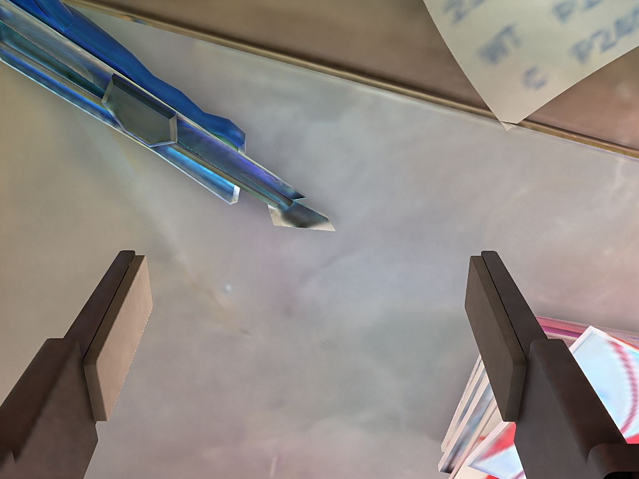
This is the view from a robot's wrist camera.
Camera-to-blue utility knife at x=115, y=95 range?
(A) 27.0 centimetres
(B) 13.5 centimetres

A

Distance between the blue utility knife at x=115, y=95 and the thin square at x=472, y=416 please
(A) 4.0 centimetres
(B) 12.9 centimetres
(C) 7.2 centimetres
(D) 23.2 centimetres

D

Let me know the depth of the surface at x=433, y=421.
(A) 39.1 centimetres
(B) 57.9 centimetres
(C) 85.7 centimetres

A

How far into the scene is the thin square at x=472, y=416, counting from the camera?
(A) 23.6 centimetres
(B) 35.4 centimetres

B

